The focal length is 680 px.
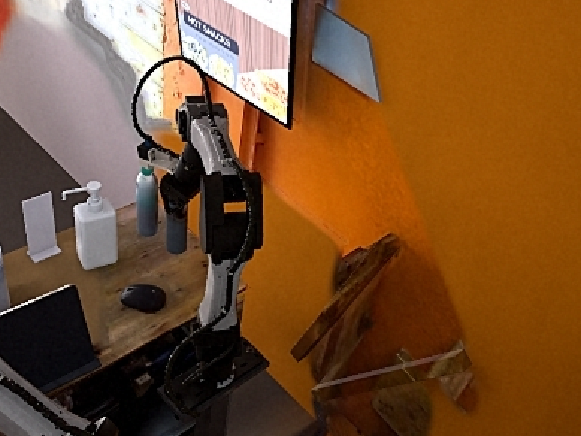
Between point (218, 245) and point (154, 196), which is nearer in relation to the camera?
point (218, 245)

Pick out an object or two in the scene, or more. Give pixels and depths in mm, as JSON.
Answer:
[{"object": "black mouse", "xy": [135, 297], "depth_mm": 1426}, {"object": "white pump bottle", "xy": [103, 242], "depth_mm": 1466}, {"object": "white sign stand", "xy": [42, 247], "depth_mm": 1513}]

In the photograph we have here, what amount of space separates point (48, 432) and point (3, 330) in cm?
45.6

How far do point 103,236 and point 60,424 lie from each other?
0.735m

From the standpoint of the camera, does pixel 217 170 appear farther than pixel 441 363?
No

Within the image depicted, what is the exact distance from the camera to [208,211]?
3.363 ft

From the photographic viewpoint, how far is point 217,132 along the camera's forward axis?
1.114 meters

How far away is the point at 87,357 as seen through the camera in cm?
128.0

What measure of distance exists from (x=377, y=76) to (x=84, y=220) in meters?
0.838

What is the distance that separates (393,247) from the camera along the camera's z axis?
1943mm

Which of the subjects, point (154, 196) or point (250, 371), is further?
point (154, 196)

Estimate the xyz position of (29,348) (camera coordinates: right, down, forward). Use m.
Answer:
(-0.459, 0.229, 1.198)

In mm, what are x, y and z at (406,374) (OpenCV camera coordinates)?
(354, 474, 2083)

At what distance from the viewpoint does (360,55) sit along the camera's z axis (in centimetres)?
178.6

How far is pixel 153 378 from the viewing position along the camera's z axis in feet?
5.551

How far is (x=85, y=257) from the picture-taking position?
1.469 meters

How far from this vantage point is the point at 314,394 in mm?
2528

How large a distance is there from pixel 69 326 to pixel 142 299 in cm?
20.9
